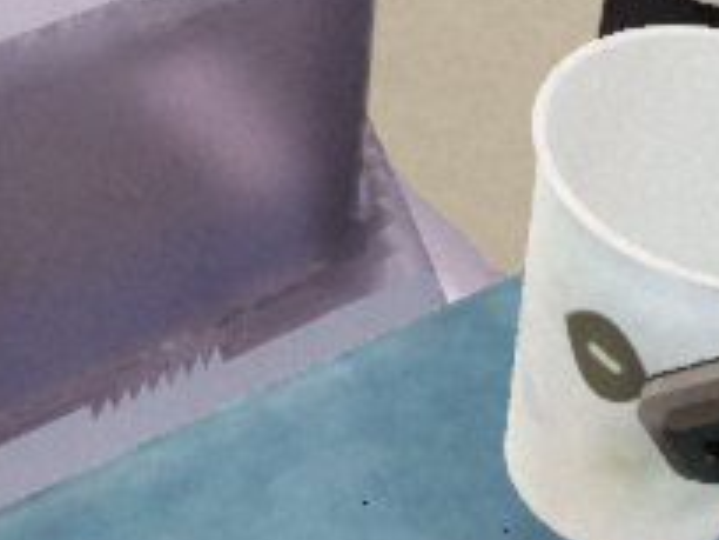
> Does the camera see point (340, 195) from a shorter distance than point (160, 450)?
No.
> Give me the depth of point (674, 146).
About 42.1 cm.
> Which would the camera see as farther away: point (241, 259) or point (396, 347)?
Point (241, 259).
